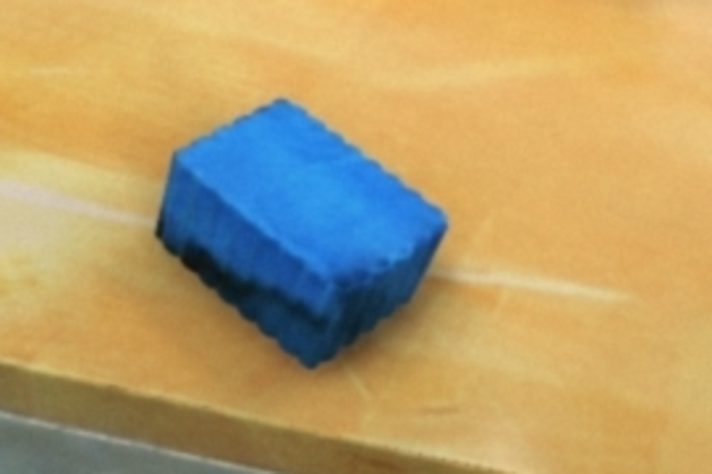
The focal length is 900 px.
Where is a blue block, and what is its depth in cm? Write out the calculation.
Position in the image: (333, 250)
Edges: (184, 146), (397, 306)
Size in pixels = √((397 - 184)² + (306 - 146)²) = 266 px
Actual size ≈ 7.1 cm
Distance from the camera = focal length · actual size / size in pixels = 900 · 7.1 / 266 = 24.0 cm
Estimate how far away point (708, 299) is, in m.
0.286
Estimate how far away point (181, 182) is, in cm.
23.1
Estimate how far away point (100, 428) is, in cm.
22.1
